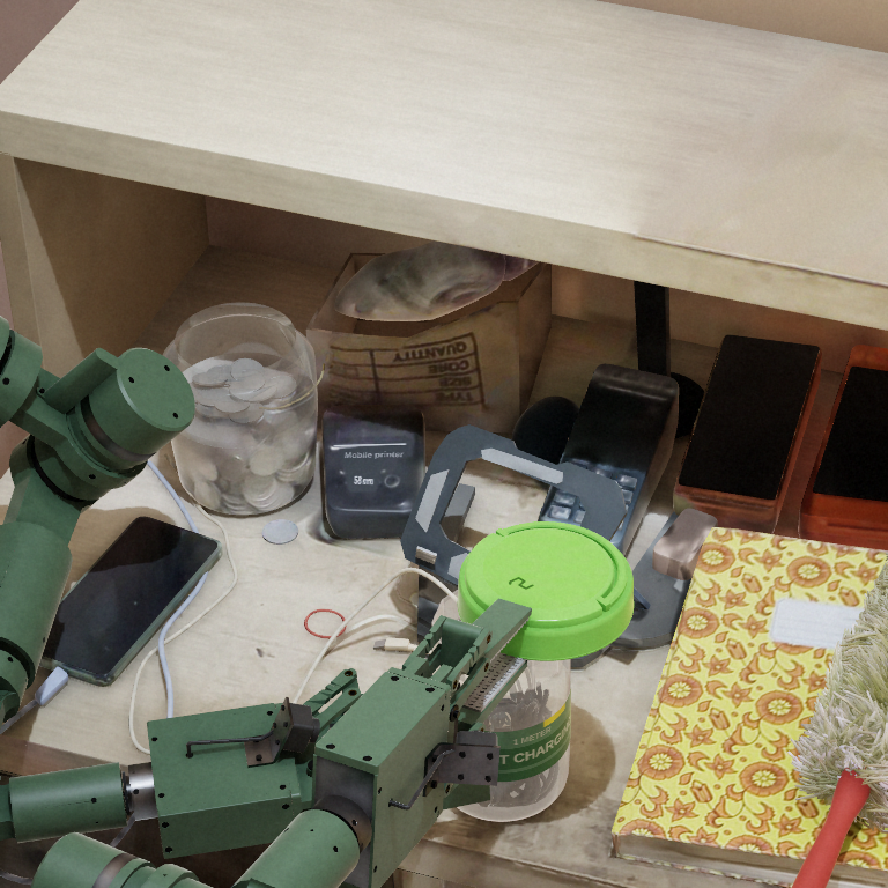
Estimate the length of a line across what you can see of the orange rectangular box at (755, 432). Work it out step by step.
Actual size ≈ 8.3 cm
Edge pixels: (697, 415), (799, 446)
Size in the image = √((799 − 697)² + (446 − 415)²) = 107 px
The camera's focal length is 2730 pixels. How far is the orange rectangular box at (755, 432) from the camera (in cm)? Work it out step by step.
Distance from the camera = focal length × actual size ÷ size in the image = 2730 × 8.3 ÷ 107 = 211.8 cm
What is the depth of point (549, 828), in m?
1.849
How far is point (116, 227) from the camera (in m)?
2.192
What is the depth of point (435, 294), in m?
2.164
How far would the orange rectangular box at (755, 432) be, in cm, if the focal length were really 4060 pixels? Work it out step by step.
Distance from the camera = focal length × actual size ÷ size in the image = 4060 × 8.3 ÷ 107 = 314.9 cm
